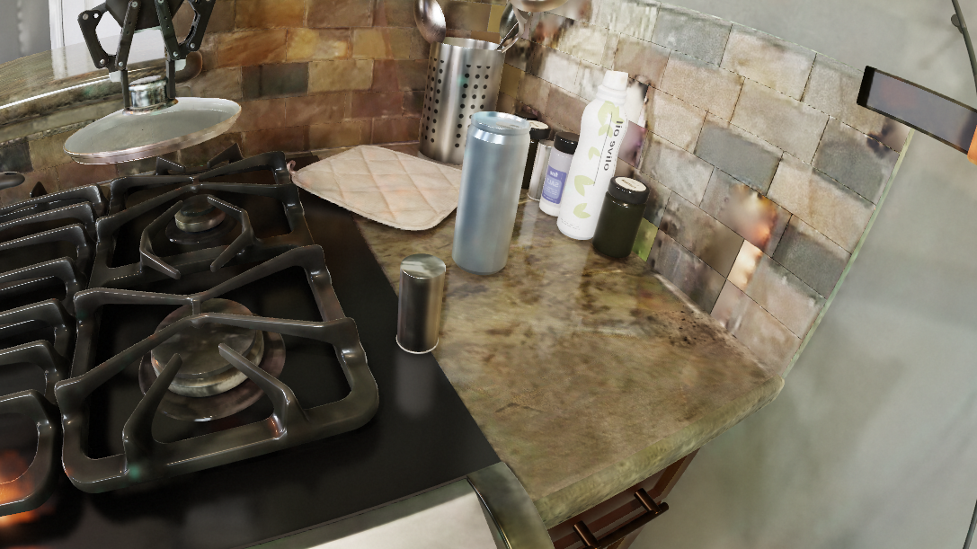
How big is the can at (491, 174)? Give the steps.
Physical span ≈ 15.9 cm
Edge pixels: (475, 274), (502, 113)
Apparent span = √((502 - 475)² + (274 - 113)²) = 163 px
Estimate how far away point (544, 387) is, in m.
0.39
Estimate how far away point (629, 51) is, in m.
0.53
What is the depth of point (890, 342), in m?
0.36
